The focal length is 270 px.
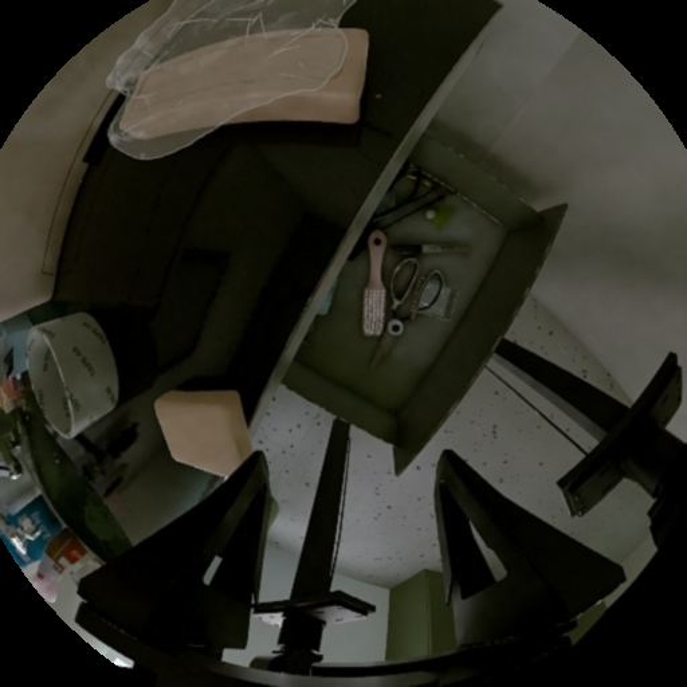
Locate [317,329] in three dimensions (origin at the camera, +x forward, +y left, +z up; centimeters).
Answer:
(42.6, 4.1, 2.2)

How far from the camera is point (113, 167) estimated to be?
0.11 m

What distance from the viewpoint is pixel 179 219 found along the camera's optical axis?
11.4 cm

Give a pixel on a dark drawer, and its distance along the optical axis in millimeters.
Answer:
[494, 266], 365 millimeters

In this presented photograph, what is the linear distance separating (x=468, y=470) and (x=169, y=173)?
197 millimetres

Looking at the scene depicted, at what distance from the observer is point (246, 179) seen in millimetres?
107

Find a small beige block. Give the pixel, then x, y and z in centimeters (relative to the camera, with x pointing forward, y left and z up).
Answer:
(184, 423), at (11.7, 8.0, -4.0)

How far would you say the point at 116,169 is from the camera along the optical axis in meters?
0.11

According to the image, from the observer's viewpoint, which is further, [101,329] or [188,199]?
[101,329]

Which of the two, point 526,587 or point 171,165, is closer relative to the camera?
point 526,587

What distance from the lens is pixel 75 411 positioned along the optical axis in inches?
3.98

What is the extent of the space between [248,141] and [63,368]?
0.523 ft

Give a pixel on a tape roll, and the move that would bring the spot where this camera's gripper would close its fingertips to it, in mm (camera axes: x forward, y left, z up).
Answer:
(81, 392), offset (9, 159, 18)

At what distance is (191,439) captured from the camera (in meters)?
0.12

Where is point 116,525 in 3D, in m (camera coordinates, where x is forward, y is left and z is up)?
(0.359, 0.515, -0.412)

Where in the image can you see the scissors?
(389, 336)

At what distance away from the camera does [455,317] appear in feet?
1.33

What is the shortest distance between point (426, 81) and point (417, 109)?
0.02m

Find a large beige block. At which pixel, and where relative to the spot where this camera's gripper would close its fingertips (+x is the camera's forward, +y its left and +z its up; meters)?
(161, 113), offset (-0.023, 0.089, 0.155)

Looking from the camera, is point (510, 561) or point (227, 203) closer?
point (510, 561)

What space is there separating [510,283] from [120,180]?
1.316 ft

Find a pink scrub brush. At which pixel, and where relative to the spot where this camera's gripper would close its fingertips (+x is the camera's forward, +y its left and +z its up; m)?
(376,294), offset (0.299, -0.045, 0.120)

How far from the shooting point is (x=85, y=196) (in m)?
0.11
